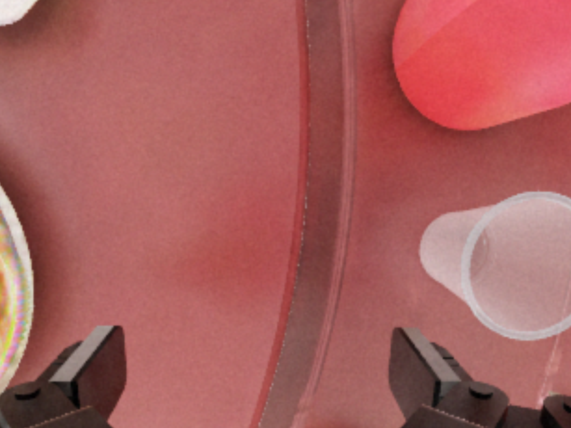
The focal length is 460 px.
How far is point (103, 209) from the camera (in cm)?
23.9
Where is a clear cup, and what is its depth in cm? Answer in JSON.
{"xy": [542, 263], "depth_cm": 24.7}
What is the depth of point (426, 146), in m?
0.281
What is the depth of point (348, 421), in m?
0.303
